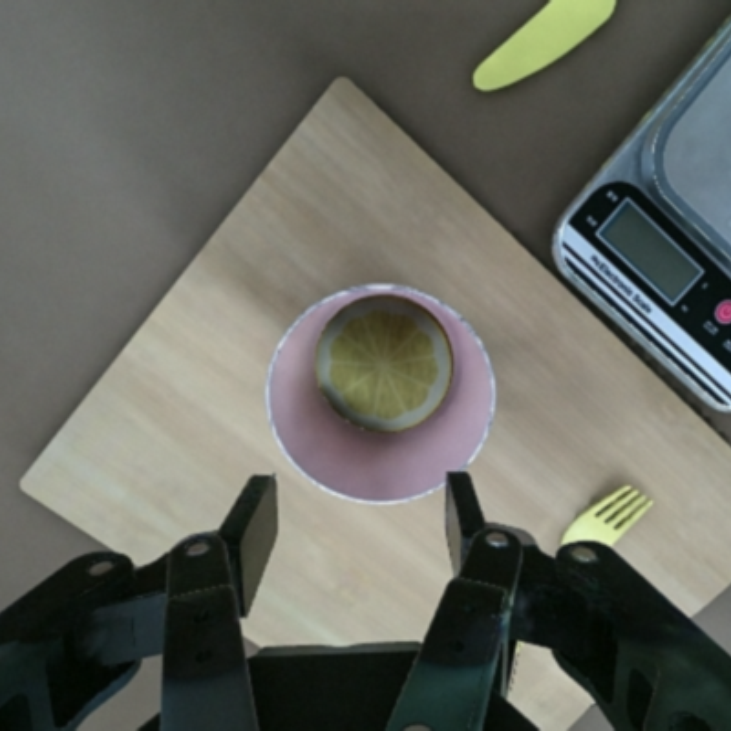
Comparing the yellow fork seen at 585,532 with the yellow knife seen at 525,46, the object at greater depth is the yellow fork.
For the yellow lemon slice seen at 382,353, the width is 5.7 centimetres.
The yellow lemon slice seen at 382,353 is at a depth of 21.0 centimetres.
